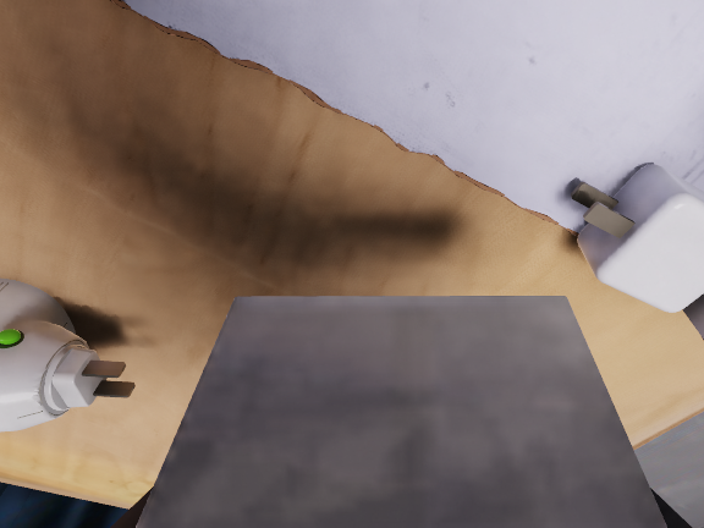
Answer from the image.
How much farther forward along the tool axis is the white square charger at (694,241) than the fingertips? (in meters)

About 0.055 meters

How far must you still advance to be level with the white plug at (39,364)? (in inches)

About 2.3 inches

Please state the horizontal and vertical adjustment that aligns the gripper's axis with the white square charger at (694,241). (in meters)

Right 0.085 meters; up 0.020 meters

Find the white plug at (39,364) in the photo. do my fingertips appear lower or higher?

Lower

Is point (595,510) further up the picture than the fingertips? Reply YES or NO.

NO

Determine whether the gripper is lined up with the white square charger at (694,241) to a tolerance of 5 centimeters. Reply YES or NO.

NO

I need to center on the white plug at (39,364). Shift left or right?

Left

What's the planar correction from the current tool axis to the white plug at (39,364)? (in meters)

Left 0.123 meters; down 0.027 meters

